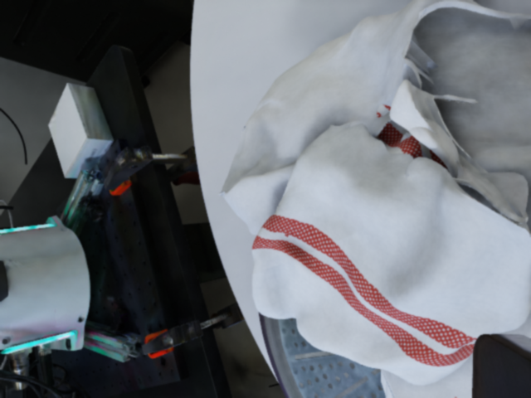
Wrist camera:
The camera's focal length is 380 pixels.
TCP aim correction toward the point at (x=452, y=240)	7.6cm right, then 1.6cm up
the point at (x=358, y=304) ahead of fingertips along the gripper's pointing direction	11.8cm
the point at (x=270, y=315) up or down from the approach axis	down
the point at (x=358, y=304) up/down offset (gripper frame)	2.6cm down
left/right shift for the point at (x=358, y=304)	5.6cm right
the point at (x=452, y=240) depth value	14.0cm
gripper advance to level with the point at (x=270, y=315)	15.8cm
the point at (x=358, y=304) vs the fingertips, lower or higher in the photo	higher
